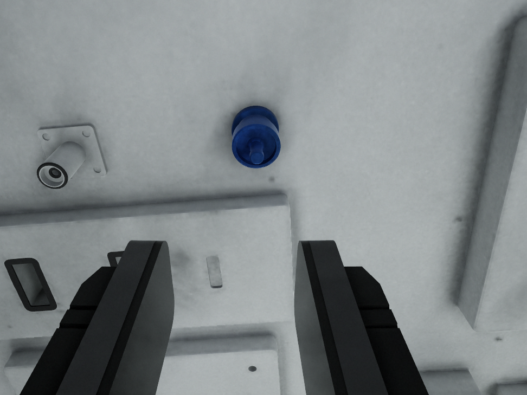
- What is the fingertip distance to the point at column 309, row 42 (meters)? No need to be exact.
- 0.07 meters
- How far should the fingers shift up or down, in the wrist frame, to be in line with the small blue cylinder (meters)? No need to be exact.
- up by 0.02 meters
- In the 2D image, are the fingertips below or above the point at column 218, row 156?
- below
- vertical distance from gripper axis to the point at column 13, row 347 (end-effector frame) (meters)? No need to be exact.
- down by 0.08 meters
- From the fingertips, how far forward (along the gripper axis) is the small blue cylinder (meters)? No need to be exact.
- 0.05 meters
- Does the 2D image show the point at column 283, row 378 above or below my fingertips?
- below
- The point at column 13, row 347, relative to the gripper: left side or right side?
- left
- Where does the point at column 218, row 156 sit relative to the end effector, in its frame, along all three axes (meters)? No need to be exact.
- left by 0.01 meters, up by 0.00 meters, forward by 0.06 meters
